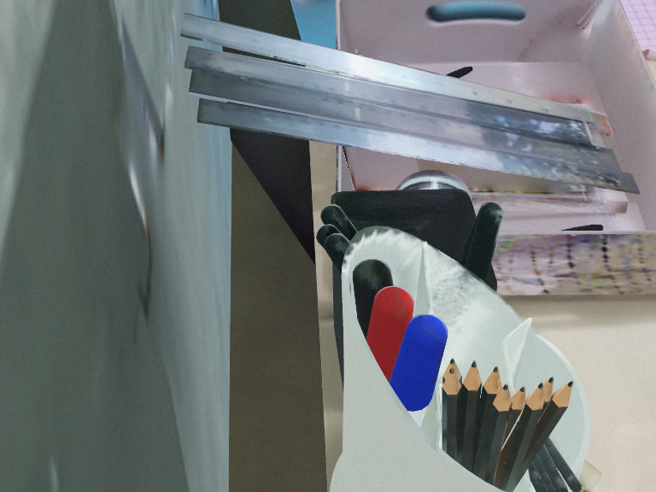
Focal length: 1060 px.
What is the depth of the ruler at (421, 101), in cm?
76.5
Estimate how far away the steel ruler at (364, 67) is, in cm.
79.0
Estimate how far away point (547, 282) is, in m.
0.666
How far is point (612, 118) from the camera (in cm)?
80.6
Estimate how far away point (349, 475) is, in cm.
50.6
